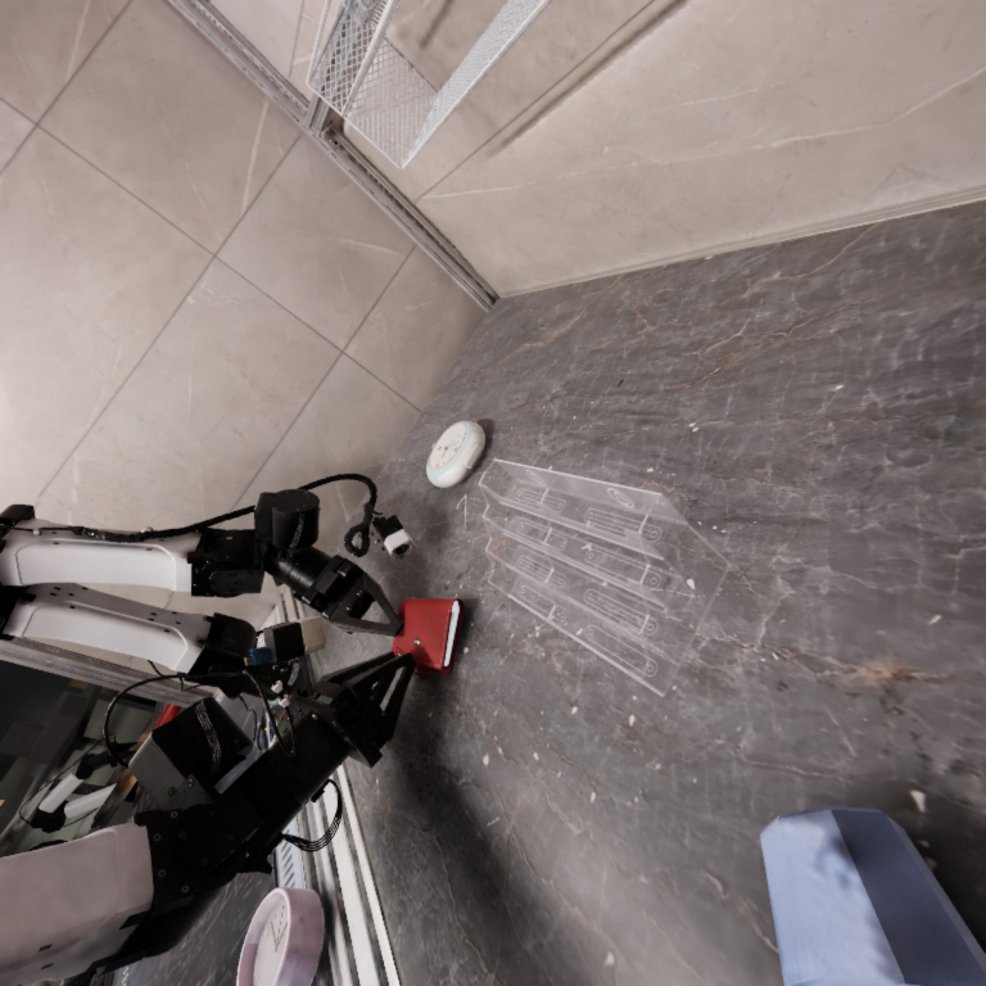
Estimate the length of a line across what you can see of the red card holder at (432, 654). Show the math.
True size ≈ 8.8 cm
Opposite edges: (419, 677), (433, 598)
Apparent size = √((433 − 419)² + (677 − 598)²) = 80 px
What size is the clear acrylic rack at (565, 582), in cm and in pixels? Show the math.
True size ≈ 22.6 cm
Opposite edges: (481, 477), (703, 622)
Apparent size = √((703 − 481)² + (622 − 477)²) = 265 px
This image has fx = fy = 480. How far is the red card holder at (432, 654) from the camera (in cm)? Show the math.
Depth = focal length × true size / apparent size = 480 × 8.8 / 80 = 52.8 cm
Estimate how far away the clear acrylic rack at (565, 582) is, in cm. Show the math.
Depth = focal length × true size / apparent size = 480 × 22.6 / 265 = 40.9 cm
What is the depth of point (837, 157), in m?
0.412
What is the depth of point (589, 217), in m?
0.662
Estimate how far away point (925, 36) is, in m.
0.319
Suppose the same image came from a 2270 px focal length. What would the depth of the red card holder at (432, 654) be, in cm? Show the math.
Depth = focal length × true size / apparent size = 2270 × 8.8 / 80 = 249.7 cm
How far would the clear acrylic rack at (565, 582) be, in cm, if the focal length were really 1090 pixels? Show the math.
Depth = focal length × true size / apparent size = 1090 × 22.6 / 265 = 93.0 cm
